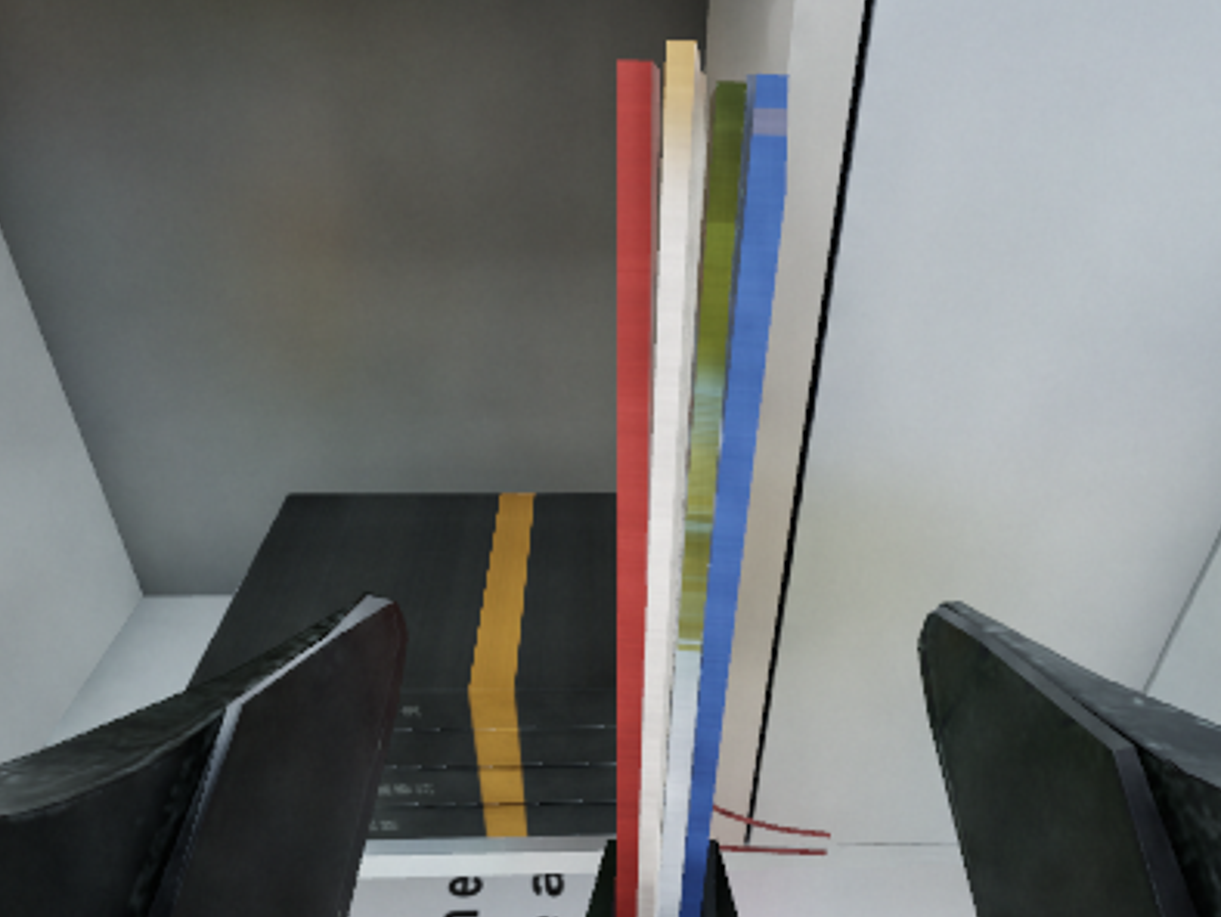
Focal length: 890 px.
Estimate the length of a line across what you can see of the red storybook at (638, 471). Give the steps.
Physical size ≈ 15.4 cm
Endpoints: (638, 62), (638, 826)
Size in the image = 826 - 62 = 764 px
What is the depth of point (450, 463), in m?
0.560
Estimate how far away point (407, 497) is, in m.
0.499
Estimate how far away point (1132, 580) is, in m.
0.361
